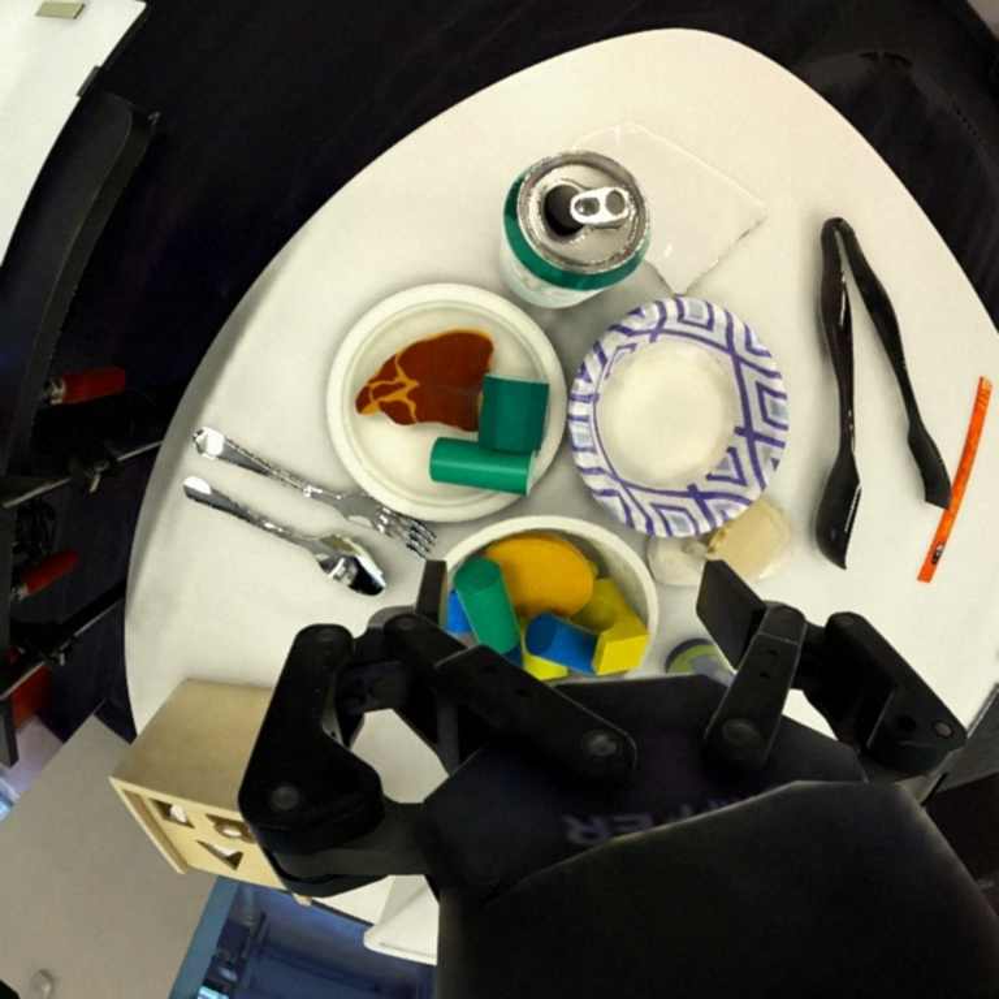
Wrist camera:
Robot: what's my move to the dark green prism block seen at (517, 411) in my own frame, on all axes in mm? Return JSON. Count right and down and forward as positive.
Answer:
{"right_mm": -15, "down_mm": -39, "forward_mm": 118}
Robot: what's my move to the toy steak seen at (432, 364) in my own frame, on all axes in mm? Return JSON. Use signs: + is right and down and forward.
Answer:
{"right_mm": -65, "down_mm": -65, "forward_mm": 145}
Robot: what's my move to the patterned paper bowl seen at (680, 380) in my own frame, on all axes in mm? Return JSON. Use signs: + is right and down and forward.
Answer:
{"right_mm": 97, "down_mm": -58, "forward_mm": 158}
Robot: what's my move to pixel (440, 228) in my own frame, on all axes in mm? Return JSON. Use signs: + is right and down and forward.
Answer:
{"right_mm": -62, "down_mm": -155, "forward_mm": 163}
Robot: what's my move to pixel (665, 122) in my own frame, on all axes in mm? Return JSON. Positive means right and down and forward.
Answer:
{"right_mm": 90, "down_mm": -245, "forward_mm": 163}
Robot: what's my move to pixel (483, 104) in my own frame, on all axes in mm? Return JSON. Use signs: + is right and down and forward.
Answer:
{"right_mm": -35, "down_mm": -248, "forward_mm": 163}
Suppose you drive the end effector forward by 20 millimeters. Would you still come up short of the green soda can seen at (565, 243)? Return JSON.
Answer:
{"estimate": true}
